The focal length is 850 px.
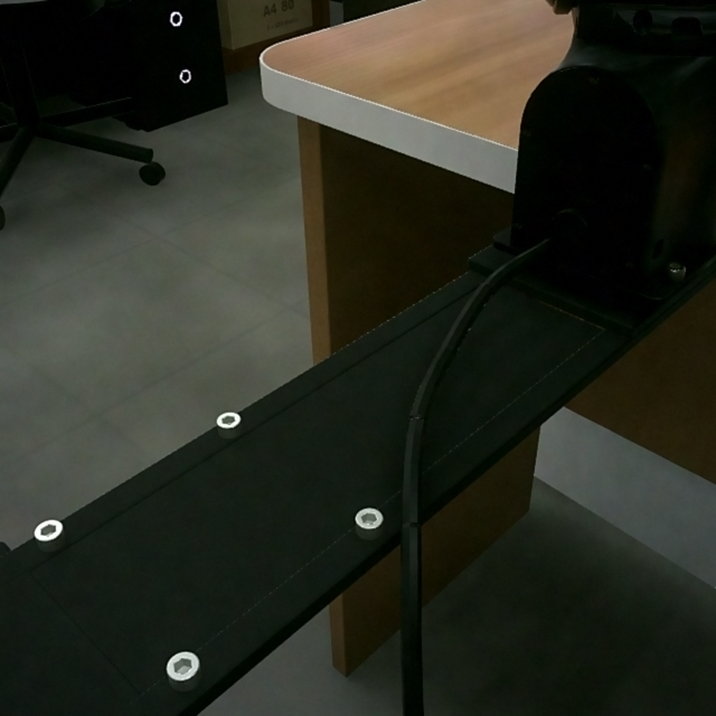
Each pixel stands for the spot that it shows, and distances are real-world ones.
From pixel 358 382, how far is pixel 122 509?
0.100 m

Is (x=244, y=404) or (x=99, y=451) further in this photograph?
(x=244, y=404)

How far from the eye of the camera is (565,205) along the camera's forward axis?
0.333 meters

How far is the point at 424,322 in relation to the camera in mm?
355

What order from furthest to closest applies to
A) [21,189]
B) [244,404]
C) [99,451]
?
1. [21,189]
2. [244,404]
3. [99,451]

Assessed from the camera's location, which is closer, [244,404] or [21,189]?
[244,404]

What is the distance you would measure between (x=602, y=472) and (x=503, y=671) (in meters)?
0.299

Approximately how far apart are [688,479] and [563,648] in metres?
0.262

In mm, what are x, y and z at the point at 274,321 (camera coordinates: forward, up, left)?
(1666, 71, 163)

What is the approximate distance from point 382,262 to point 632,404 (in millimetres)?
394

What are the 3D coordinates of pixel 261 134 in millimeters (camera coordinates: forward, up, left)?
(2448, 643, 279)

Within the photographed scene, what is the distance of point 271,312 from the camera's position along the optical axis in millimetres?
1692

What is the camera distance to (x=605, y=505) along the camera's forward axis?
1176mm

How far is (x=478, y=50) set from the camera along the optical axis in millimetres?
611

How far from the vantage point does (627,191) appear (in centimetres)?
31.2

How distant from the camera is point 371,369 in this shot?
330mm

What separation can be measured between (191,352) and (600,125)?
1.342 meters

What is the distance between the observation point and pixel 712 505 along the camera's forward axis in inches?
41.07

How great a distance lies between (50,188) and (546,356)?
2.086m

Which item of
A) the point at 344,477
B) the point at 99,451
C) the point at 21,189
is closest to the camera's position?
the point at 344,477

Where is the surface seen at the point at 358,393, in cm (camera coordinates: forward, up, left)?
(31.8, -1.3, 0.0)

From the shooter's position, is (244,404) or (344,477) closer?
(344,477)

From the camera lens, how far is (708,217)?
0.344 m
